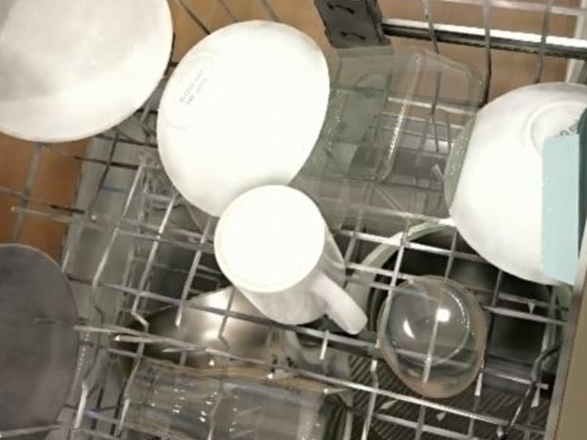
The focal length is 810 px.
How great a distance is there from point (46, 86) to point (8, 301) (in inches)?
6.98

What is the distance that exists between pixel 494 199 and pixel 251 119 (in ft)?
0.594

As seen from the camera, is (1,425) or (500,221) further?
(1,425)

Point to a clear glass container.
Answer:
(435, 334)

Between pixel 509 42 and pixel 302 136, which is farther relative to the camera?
pixel 509 42

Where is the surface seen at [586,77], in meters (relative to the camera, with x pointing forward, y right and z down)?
(0.818, 0.299, -0.145)

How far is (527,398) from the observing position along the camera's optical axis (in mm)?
583

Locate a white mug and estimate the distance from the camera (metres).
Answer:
(270, 260), 0.569 metres

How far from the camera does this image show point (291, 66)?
595 mm

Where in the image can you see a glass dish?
[386,179]

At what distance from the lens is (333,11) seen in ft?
1.963

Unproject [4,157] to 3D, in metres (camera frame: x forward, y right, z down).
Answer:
(1.433, -0.513, -0.111)

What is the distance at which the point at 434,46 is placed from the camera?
63.2cm

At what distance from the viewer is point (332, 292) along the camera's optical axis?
0.563 m

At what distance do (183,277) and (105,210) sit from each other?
0.492ft

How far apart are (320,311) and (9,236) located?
930mm

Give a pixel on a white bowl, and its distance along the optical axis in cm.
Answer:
(105, 40), 65.8 cm

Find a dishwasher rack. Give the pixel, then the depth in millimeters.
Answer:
(315, 363), 689 millimeters

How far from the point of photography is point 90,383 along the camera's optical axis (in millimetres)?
1121

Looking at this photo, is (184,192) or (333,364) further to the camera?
(333,364)

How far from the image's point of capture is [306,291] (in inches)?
22.87

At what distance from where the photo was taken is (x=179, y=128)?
0.613 m
